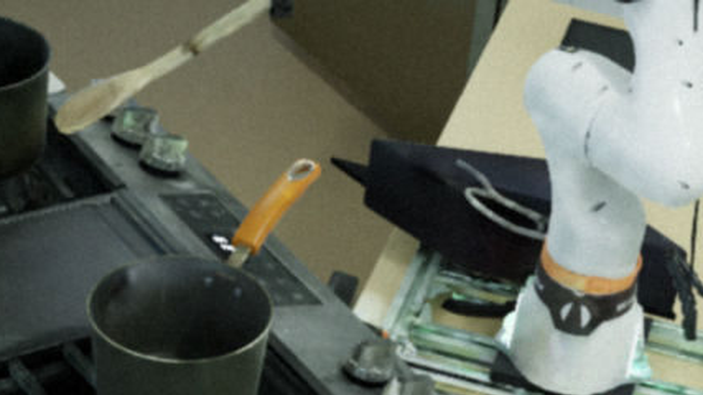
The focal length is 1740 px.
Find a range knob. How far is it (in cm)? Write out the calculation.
Location: (367, 364)
Endpoints: (344, 359), (391, 359)
Span in pixels = 391 - 344 = 47 px
True span ≈ 5.1 cm
Distance from the camera = focal length × true span / span in pixels = 1740 × 5.1 / 47 = 188.8 cm
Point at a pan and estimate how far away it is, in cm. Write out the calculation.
Location: (209, 361)
Endpoints: (115, 269), (273, 314)
Span in pixels = √((273 - 115)² + (314 - 269)²) = 164 px
True span ≈ 15.8 cm
Distance from the camera = focal length × true span / span in pixels = 1740 × 15.8 / 164 = 167.6 cm
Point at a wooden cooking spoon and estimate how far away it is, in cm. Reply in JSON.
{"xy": [101, 91], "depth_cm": 169.2}
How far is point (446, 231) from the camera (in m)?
2.267
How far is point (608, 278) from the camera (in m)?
2.009
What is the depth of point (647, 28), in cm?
186.1
